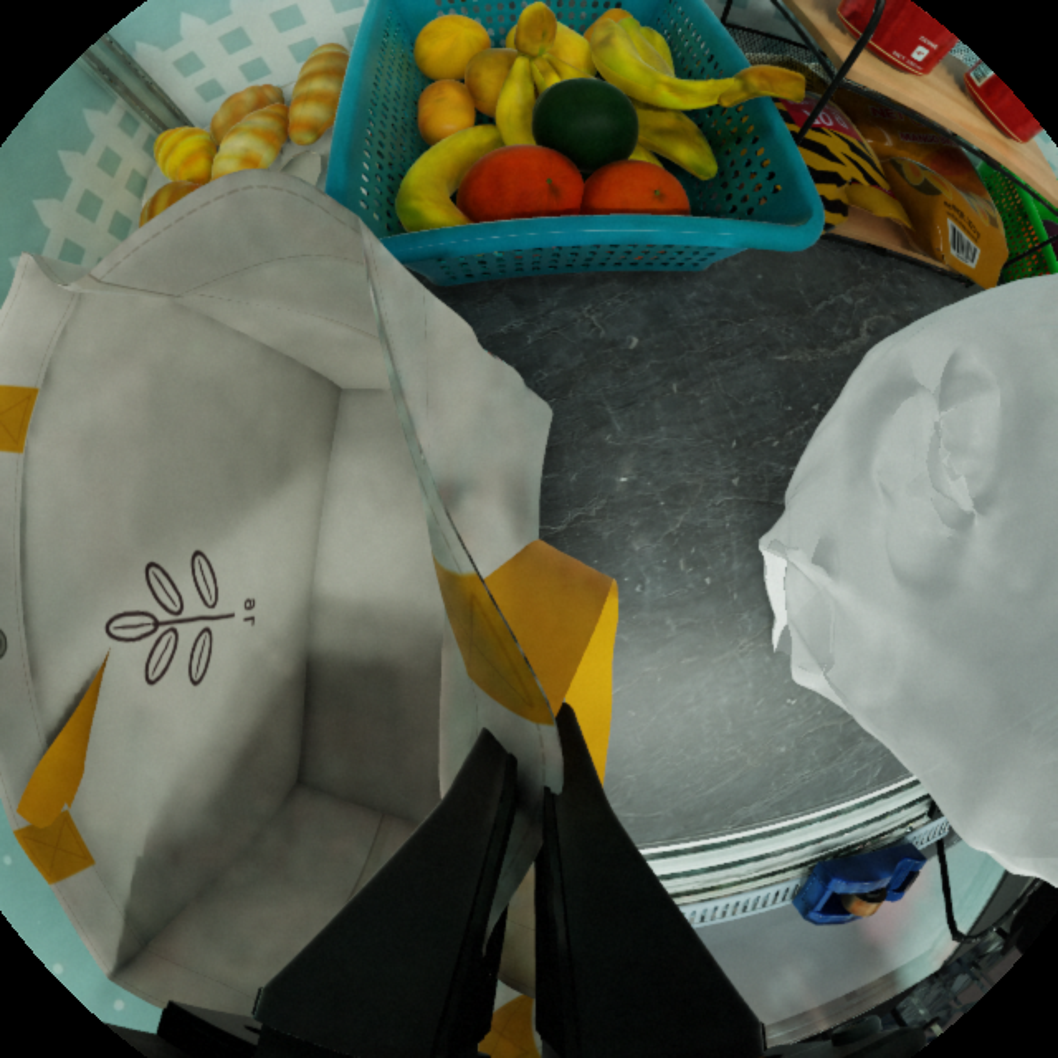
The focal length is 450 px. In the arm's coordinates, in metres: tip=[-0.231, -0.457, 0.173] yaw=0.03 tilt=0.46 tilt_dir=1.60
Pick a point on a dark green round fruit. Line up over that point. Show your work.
Dark green round fruit: at (579, 116)
Going straight down, the gripper lands at: (536, 587)
Error right in the image ≈ 0.012 m
Error up in the image ≈ 0.273 m
Image right, in the arm's axes = (cos(yaw), sin(yaw)) = (cos(0.03), sin(0.03)) = (1.000, 0.030)
Image up, in the arm's axes = (-sin(yaw), cos(yaw)) = (-0.030, 1.000)
Move = error right × image right + error up × image up = 0.012 × (1.000, 0.030) + 0.273 × (-0.030, 1.000) = (0.004, 0.273) m
New position = tip + move = (-0.231, -0.457) + (0.004, 0.273) = (-0.227, -0.184) m
Length of the move = √(0.004² + 0.273²) = 0.273 m
Lined up before moving (within 0.02 m)? 0.273 ≥ 0.02, so no
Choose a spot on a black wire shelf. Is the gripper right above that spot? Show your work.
Black wire shelf: at (805, 128)
Going straight down, the gripper lands at: (536, 587)
Error right in the image ≈ 0.140 m
Error up in the image ≈ 0.276 m
Image right, in the arm's axes = (cos(yaw), sin(yaw)) = (cos(0.03), sin(0.03)) = (1.000, 0.030)
Image up, in the arm's axes = (-sin(yaw), cos(yaw)) = (-0.030, 1.000)
Move = error right × image right + error up × image up = 0.140 × (1.000, 0.030) + 0.276 × (-0.030, 1.000) = (0.132, 0.280) m
New position = tip + move = (-0.231, -0.457) + (0.132, 0.280) = (-0.099, -0.177) m
Length of the move = √(0.132² + 0.280²) = 0.310 m
Lined up (within 0.02 m)? 0.310 ≥ 0.02, so no
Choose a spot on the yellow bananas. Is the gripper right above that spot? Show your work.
Yellow bananas: at (638, 53)
Going straight down, the gripper lands at: (536, 587)
Error right in the image ≈ 0.058 m
Error up in the image ≈ 0.392 m
Image right, in the arm's axes = (cos(yaw), sin(yaw)) = (cos(0.03), sin(0.03)) = (1.000, 0.030)
Image up, in the arm's axes = (-sin(yaw), cos(yaw)) = (-0.030, 1.000)
Move = error right × image right + error up × image up = 0.058 × (1.000, 0.030) + 0.392 × (-0.030, 1.000) = (0.046, 0.394) m
New position = tip + move = (-0.231, -0.457) + (0.046, 0.394) = (-0.185, -0.063) m
Length of the move = √(0.046² + 0.394²) = 0.397 m
Lined up (within 0.02 m)? 0.397 ≥ 0.02, so no
